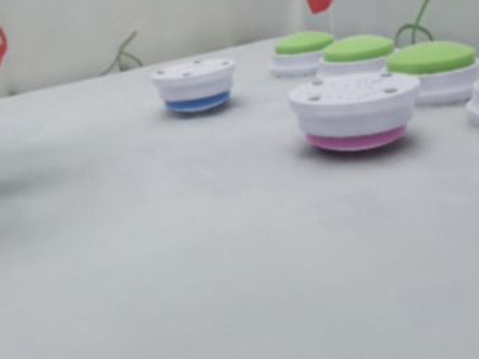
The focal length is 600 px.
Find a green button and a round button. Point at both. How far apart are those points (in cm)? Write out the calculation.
Green button: pixel (299, 48), depth ≈ 68.4 cm
Round button: pixel (385, 106), depth ≈ 37.9 cm
Offset across the image ≈ 10.3 cm
Depth offset = 68.4 − 37.9 = 30.5 cm
Total distance = √(offset across the image² + depth offset²) = √(10.3² + 30.5²) = 32.2 cm
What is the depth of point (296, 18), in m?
1.004
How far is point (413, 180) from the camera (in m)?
0.354
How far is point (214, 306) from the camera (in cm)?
26.4
